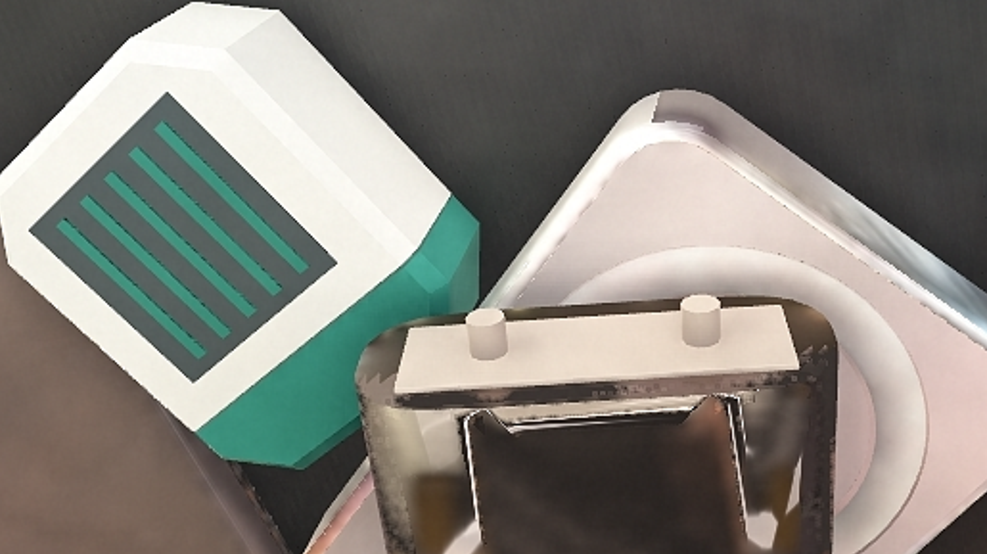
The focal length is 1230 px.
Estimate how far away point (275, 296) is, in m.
0.151
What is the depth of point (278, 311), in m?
0.152
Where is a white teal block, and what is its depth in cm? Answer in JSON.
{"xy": [207, 186], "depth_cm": 14.5}
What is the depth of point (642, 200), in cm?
14.7
